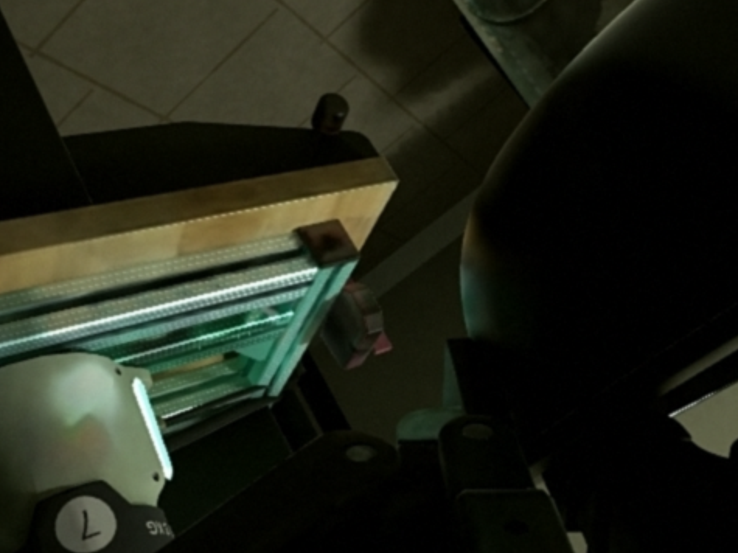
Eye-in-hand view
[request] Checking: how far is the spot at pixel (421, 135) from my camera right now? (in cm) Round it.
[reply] 207 centimeters or so.
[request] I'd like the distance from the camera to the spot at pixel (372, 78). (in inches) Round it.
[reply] Somewhere near 70 inches.
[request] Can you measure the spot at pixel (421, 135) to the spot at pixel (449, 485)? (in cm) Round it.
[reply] Around 200 centimeters, point to point.
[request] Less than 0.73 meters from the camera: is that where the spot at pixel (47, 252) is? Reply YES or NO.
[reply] YES.
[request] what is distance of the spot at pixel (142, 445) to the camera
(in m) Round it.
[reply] Roughly 0.55 meters from the viewpoint.
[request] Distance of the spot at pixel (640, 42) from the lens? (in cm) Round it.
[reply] 12 centimeters from the camera.
